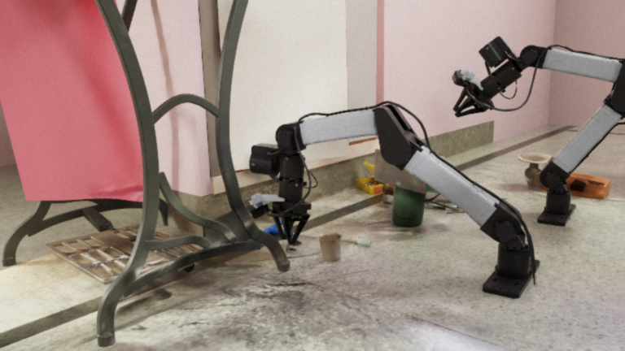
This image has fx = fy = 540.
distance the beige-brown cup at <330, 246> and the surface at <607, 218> Approximately 81 centimeters.
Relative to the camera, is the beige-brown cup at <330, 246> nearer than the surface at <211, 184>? Yes.
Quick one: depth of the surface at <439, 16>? Approximately 218 centimeters.
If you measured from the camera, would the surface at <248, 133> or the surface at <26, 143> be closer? The surface at <26, 143>.
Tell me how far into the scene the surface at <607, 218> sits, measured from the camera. Approximately 148 centimeters.
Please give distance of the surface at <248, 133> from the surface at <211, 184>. Approximately 16 centimeters.
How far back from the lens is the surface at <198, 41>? Approximately 132 centimeters.
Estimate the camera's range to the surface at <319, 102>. Approximately 147 centimeters.
